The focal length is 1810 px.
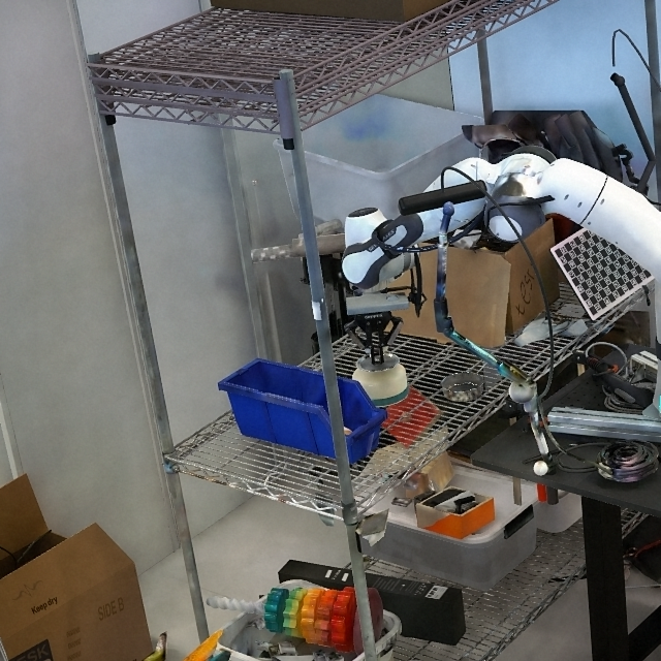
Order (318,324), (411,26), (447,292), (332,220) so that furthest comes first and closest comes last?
1. (332,220)
2. (447,292)
3. (411,26)
4. (318,324)

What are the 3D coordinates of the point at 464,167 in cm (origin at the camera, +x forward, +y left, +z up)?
(359.0, -26.6, 32.3)

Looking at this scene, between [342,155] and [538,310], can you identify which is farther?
[342,155]

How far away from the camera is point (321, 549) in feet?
16.11

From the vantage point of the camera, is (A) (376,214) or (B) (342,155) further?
(B) (342,155)

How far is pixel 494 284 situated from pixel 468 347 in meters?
0.73

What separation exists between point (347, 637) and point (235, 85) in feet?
4.20

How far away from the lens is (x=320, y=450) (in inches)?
152.01

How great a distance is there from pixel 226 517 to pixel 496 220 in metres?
1.89

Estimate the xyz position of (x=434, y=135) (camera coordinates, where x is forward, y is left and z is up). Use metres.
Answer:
(4.947, -0.284, 0.533)

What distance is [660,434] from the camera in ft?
11.91

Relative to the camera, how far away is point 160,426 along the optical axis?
3923mm

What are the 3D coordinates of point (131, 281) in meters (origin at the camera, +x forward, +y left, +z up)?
(3.787, 0.416, 0.103)

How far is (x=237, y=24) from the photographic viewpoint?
12.250ft

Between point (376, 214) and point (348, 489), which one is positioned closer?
point (348, 489)

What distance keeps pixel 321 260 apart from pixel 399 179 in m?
0.36

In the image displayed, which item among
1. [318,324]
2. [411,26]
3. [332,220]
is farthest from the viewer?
[332,220]

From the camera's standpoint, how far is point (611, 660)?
4.06m

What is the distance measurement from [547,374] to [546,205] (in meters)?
1.00

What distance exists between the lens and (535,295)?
4363 millimetres

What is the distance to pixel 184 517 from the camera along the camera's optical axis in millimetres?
4017

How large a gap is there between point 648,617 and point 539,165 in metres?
1.27

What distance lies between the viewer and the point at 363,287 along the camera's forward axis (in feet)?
12.54
